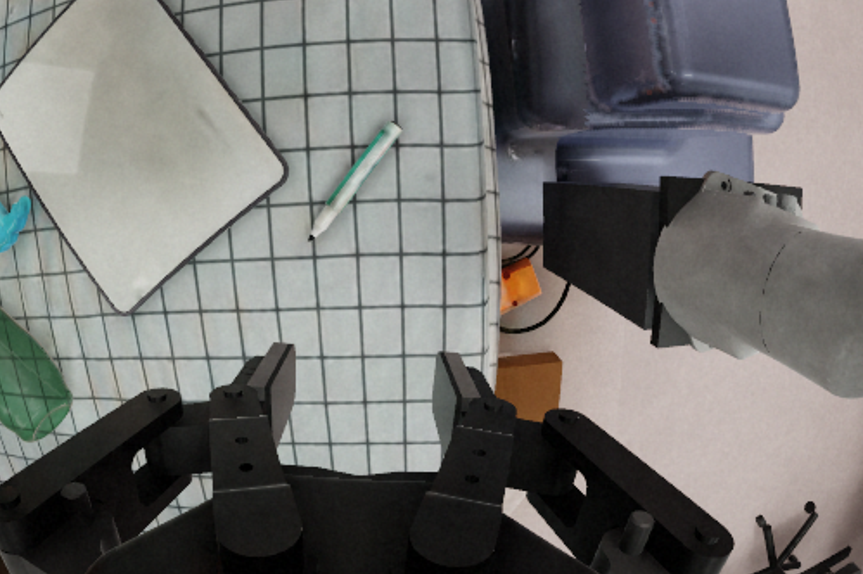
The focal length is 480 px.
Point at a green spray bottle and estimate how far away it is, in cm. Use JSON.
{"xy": [14, 369], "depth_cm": 36.5}
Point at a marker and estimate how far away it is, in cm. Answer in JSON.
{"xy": [353, 185], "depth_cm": 38.3}
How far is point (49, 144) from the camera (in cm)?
37.2
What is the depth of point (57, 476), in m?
0.071
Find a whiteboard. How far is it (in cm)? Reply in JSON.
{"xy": [121, 89], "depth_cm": 36.2}
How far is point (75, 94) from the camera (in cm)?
36.0
